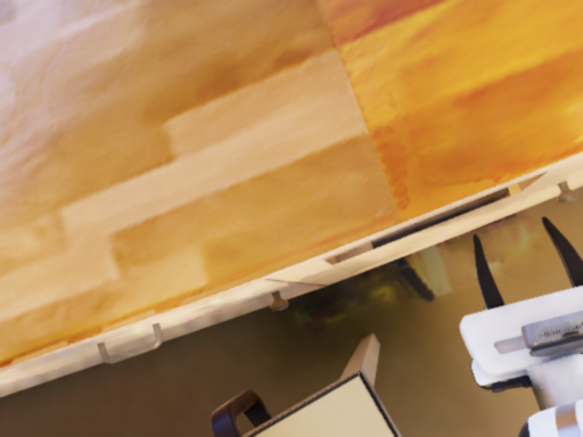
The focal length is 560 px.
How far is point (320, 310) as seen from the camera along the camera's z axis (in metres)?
1.463

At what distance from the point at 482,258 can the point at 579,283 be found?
112 millimetres

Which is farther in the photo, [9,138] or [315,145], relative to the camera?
[9,138]

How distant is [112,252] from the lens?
0.648m

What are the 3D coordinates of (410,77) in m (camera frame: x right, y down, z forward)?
(0.131, -0.155, 0.615)

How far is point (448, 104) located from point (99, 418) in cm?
133.4

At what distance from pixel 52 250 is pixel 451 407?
3.527 ft

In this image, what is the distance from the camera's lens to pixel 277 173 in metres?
0.627

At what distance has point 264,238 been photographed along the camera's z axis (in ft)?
2.032

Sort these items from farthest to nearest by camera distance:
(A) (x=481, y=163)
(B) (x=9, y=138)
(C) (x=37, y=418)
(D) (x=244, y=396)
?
(C) (x=37, y=418) → (D) (x=244, y=396) → (B) (x=9, y=138) → (A) (x=481, y=163)

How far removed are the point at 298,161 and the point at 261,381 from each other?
3.209 feet

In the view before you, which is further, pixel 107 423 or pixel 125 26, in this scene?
pixel 107 423

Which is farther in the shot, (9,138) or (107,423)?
(107,423)

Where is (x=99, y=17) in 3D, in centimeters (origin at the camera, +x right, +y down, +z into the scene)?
(-23.7, -24.8, 69.1)

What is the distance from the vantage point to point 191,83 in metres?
0.658

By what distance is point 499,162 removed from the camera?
58.7 centimetres

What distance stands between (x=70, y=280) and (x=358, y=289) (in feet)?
3.007

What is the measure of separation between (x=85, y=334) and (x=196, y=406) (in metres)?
0.922

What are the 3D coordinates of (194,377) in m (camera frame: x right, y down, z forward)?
(-0.261, 0.425, 1.497)

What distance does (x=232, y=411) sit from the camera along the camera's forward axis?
686 millimetres

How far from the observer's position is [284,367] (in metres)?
1.460

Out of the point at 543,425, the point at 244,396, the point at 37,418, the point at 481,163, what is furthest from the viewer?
the point at 37,418

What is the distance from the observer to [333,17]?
63.9cm
